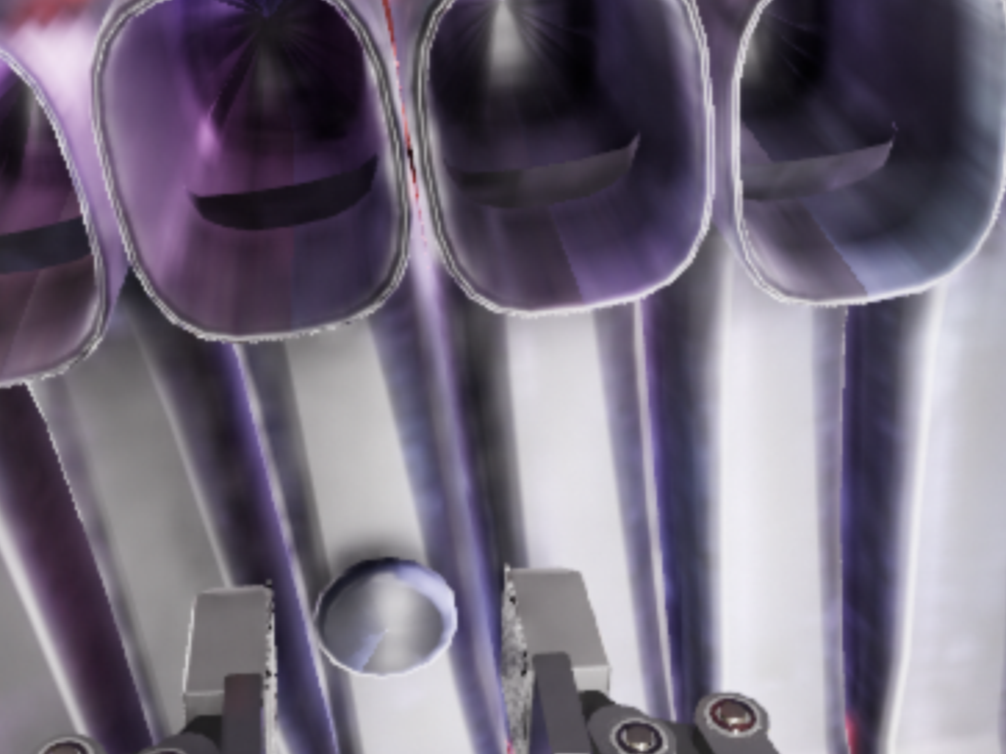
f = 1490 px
Question: Is the breadth of the small round cap @ (378, 614) smaller than 0.03 m?
a: No b: Yes
Answer: b: Yes

Question: What depth would a depth sensor at the camera report for the small round cap @ (378, 614)?
a: 0.26 m b: 0.38 m c: 0.12 m d: 0.18 m
Answer: d: 0.18 m

